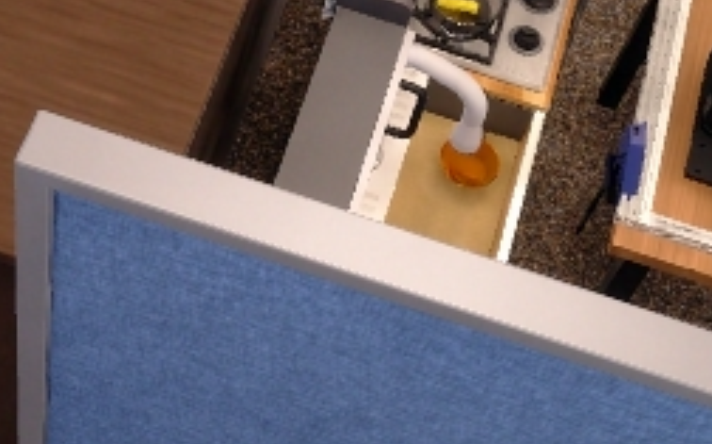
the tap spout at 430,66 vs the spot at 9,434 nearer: the tap spout at 430,66
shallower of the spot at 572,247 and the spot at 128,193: the spot at 128,193
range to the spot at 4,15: 6.2 ft
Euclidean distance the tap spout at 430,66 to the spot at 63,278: 2.5 ft
